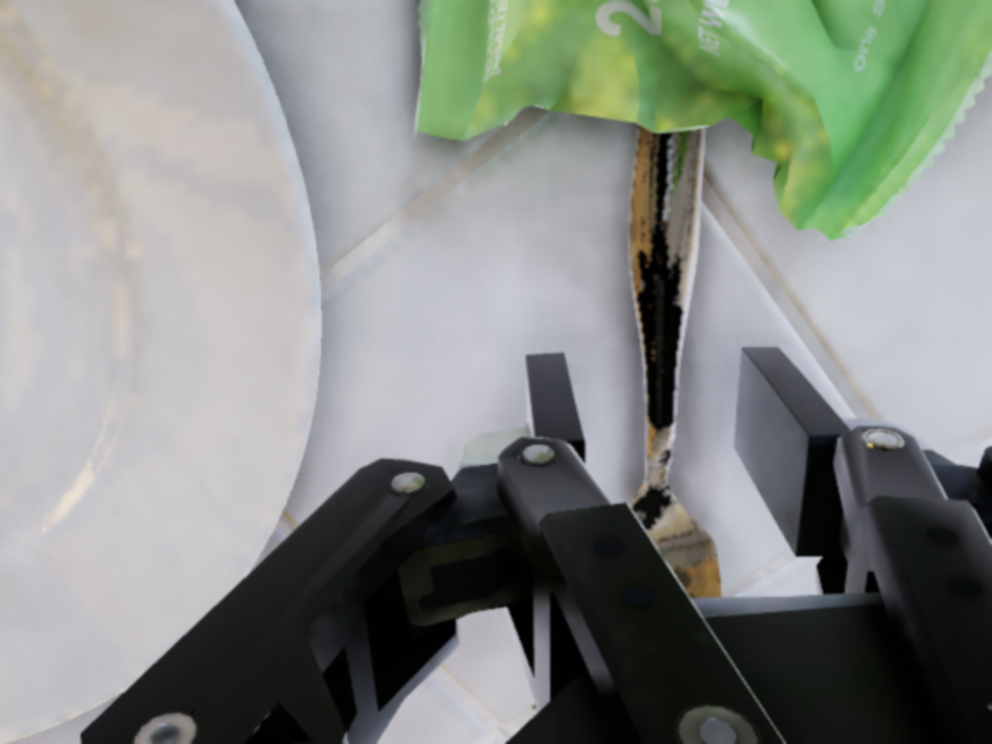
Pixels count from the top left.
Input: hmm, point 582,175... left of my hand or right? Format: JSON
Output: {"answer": "left"}
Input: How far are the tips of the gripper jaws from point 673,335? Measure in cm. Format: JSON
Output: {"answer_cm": 1.3}
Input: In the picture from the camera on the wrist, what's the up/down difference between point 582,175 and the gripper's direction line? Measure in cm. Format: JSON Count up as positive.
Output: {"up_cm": 4.0}
